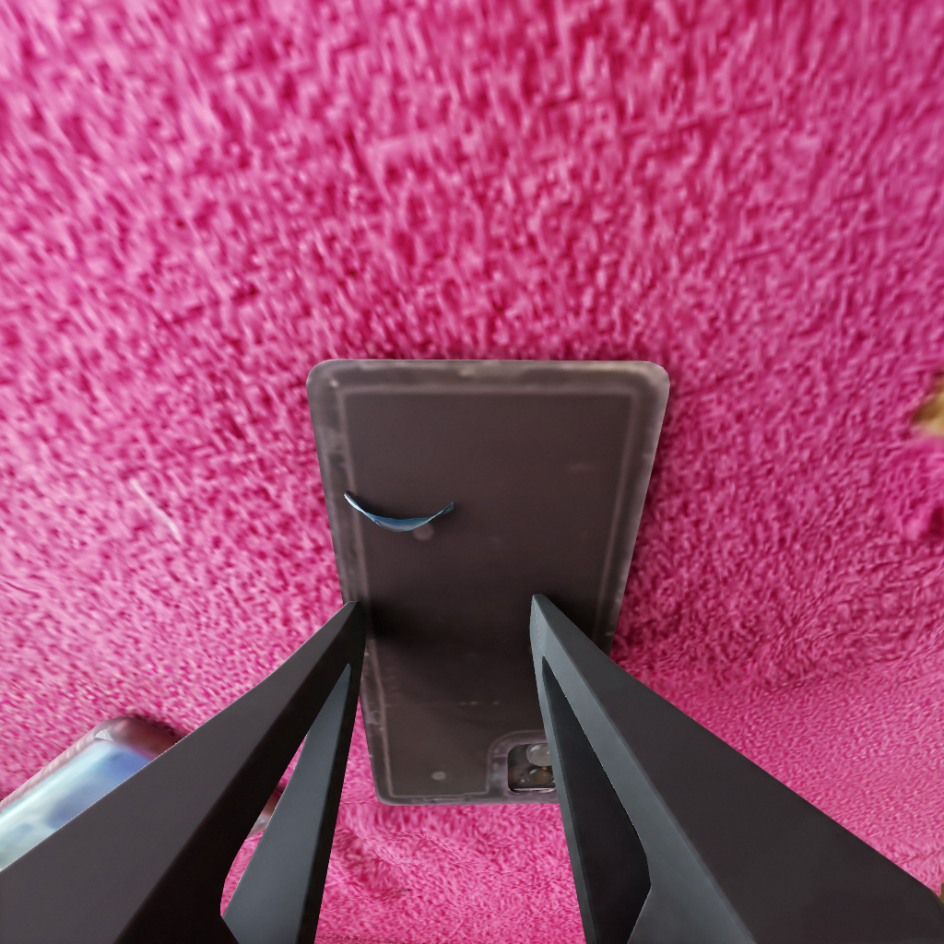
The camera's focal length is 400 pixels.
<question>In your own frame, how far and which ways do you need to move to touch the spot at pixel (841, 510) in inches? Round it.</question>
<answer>right 4, up 1, forward 0</answer>
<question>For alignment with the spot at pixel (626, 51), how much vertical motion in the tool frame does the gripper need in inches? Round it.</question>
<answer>up 5</answer>
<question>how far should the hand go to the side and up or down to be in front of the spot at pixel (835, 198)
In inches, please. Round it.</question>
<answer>right 3, up 4</answer>
